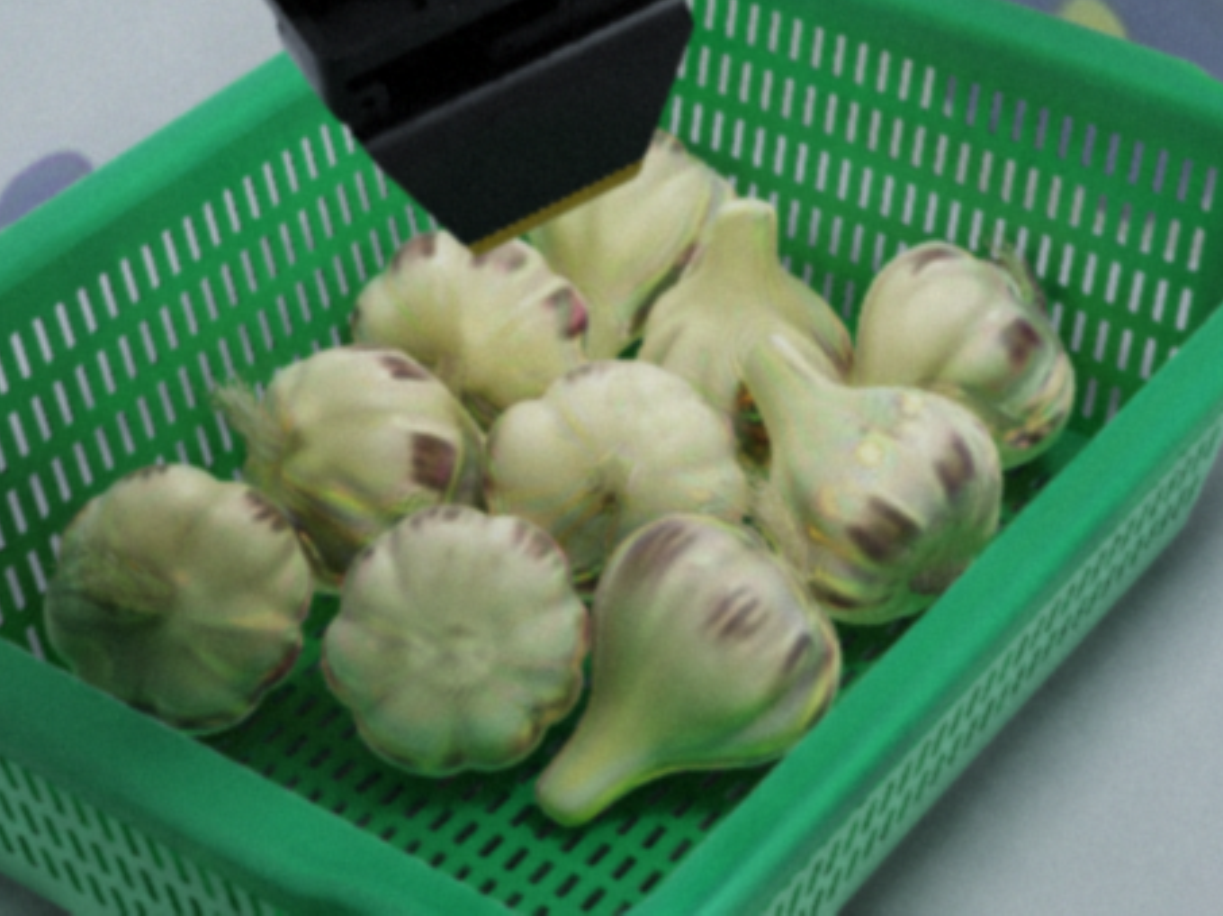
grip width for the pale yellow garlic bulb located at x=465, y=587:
2.3 inches
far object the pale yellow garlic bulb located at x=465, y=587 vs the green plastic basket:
the pale yellow garlic bulb
